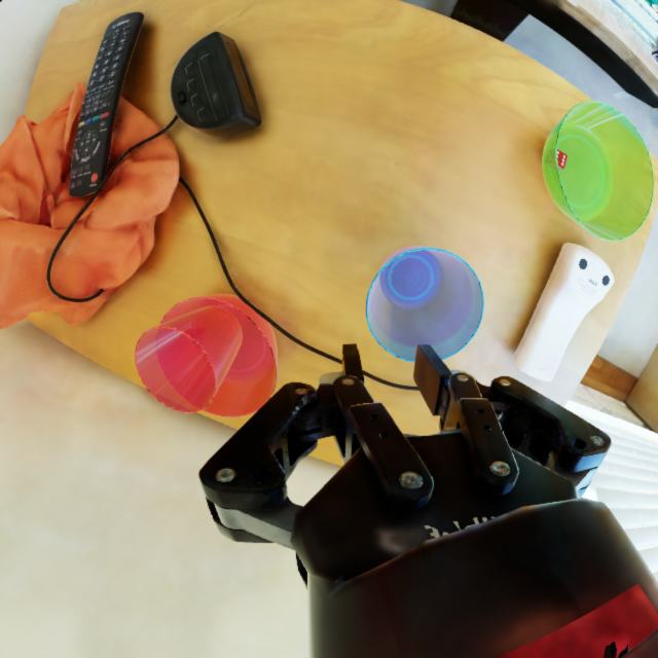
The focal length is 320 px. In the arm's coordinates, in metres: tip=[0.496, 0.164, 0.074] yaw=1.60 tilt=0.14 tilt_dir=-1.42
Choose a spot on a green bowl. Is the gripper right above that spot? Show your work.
Green bowl: pixel (605, 185)
Where the gripper would land: (380, 316)
Offset right in the picture ≈ 0.224 m
Offset up in the picture ≈ 0.133 m
Picture right, in the arm's axes = (cos(yaw), sin(yaw)) = (cos(1.60), sin(1.60)) = (-0.029, 1.000)
Picture up, in the arm's axes = (-sin(yaw), cos(yaw)) = (-1.000, -0.029)
Move = offset right * picture right + offset up * picture up = 0.224 * (-0.029, 1.000) + 0.133 * (-1.000, -0.029) = (-0.139, 0.220) m
Target = tip + move = (0.496, 0.164) + (-0.139, 0.220) = (0.357, 0.384) m
Distance to move = sqrt((-0.139)^2 + 0.220^2) = 0.260 m
Lined up (within 0.02 m)? 0.260 >= 0.02, so no
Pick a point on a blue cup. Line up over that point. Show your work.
Blue cup: pixel (426, 297)
Where the gripper would land: (380, 316)
Offset right in the picture ≈ 0.042 m
Offset up in the picture ≈ 0.004 m
Picture right, in the arm's axes = (cos(yaw), sin(yaw)) = (cos(1.60), sin(1.60)) = (-0.029, 1.000)
Picture up, in the arm's axes = (-sin(yaw), cos(yaw)) = (-1.000, -0.029)
Move = offset right * picture right + offset up * picture up = 0.042 * (-0.029, 1.000) + 0.004 * (-1.000, -0.029) = (-0.005, 0.042) m
Target = tip + move = (0.496, 0.164) + (-0.005, 0.042) = (0.491, 0.206) m
Distance to move = sqrt((-0.005)^2 + 0.042^2) = 0.042 m
Lined up before moving (within 0.02 m)? 0.042 >= 0.02, so no
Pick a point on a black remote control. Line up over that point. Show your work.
Black remote control: pixel (99, 136)
Where the gripper would land: (380, 316)
Offset right in the picture ≈ -0.252 m
Offset up in the picture ≈ 0.166 m
Picture right, in the arm's axes = (cos(yaw), sin(yaw)) = (cos(1.60), sin(1.60)) = (-0.029, 1.000)
Picture up, in the arm's axes = (-sin(yaw), cos(yaw)) = (-1.000, -0.029)
Move = offset right * picture right + offset up * picture up = -0.252 * (-0.029, 1.000) + 0.166 * (-1.000, -0.029) = (-0.159, -0.257) m
Target = tip + move = (0.496, 0.164) + (-0.159, -0.257) = (0.337, -0.093) m
Distance to move = sqrt((-0.159)^2 + (-0.257)^2) = 0.302 m
Lined up before moving (within 0.02 m)? 0.302 >= 0.02, so no
